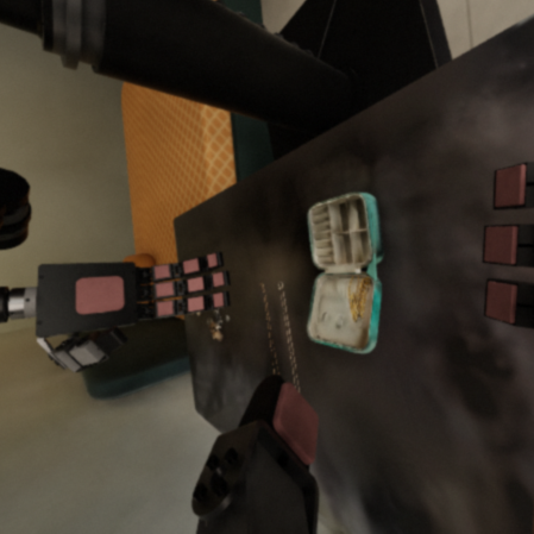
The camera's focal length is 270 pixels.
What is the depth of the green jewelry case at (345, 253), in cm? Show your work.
True size ~ 19.4 cm
Endpoints: (345, 195), (345, 349)
Size in pixels = 349 - 195 = 154 px
Distance from the camera = focal length * true size / size in pixels = 270 * 19.4 / 154 = 34.0 cm
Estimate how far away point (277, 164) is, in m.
0.484
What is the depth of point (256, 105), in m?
0.578
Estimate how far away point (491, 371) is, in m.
0.269
